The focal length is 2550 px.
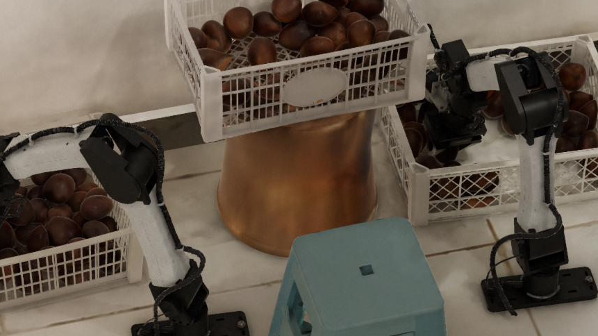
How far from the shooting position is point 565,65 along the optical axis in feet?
15.670

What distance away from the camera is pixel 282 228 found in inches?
177.26

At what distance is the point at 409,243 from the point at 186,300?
451mm

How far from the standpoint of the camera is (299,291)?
4.032 metres

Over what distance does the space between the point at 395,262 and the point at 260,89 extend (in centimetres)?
43.7

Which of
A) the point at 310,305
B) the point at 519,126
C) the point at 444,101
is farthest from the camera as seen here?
the point at 444,101

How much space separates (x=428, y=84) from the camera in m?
4.677

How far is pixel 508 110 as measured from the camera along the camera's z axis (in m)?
4.273

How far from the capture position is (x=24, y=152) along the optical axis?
4.201 m

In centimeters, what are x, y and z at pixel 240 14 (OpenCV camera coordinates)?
(-10.1, -26.6, 442.4)

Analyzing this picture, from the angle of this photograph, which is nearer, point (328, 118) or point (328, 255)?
point (328, 255)

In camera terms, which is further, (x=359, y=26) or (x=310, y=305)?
(x=359, y=26)

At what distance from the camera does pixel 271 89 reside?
4277mm

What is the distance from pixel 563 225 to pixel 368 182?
0.376 m

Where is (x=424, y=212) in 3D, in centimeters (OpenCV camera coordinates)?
(22.4, 7.9, 457.2)

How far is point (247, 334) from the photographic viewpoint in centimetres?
439.0

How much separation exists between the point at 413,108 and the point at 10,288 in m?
0.851
